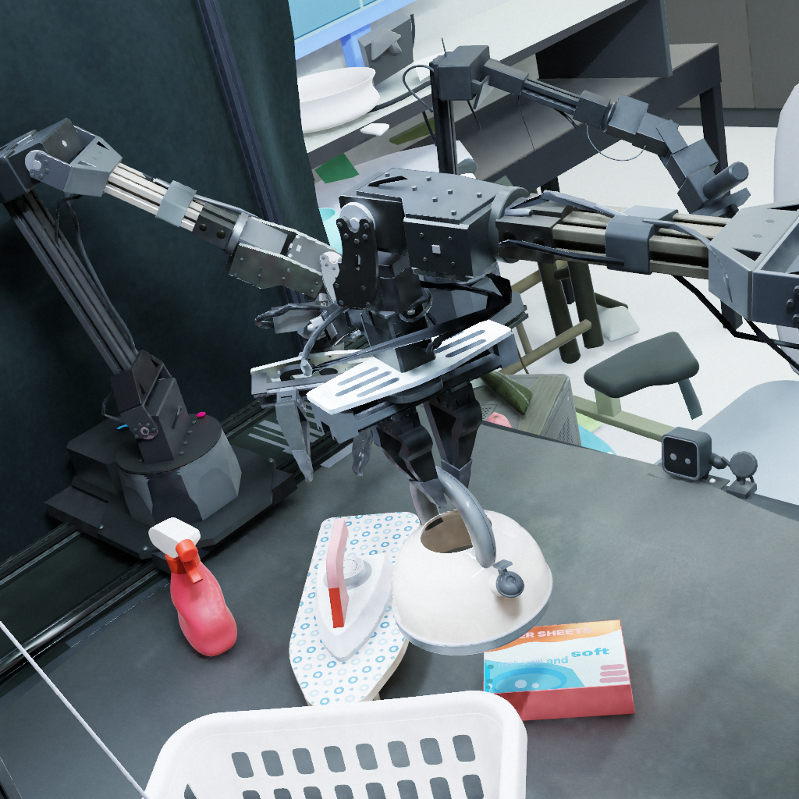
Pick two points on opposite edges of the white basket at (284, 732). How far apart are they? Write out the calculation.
Real span ≈ 27.5 cm
Opposite edges: (164, 744), (526, 744)
Apparent span = 526 - 164 = 362 px
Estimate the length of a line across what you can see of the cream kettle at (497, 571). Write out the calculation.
Real span ≈ 11.9 cm
Opposite edges: (398, 552), (552, 582)
Apparent span = sqrt((552 - 398)^2 + (582 - 552)^2) = 157 px
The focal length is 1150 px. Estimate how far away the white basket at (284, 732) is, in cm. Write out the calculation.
Depth = focal length * real span / apparent span = 1150 * 27.5 / 362 = 87.4 cm
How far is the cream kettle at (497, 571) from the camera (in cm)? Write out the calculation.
Depth = focal length * real span / apparent span = 1150 * 11.9 / 157 = 87.2 cm
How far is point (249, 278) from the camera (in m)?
1.207
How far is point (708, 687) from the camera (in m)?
0.946
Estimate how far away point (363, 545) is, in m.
1.175
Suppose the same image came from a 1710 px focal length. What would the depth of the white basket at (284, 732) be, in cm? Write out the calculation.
Depth = focal length * real span / apparent span = 1710 * 27.5 / 362 = 129.9 cm
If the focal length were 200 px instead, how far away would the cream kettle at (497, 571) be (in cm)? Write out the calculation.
Depth = focal length * real span / apparent span = 200 * 11.9 / 157 = 15.2 cm
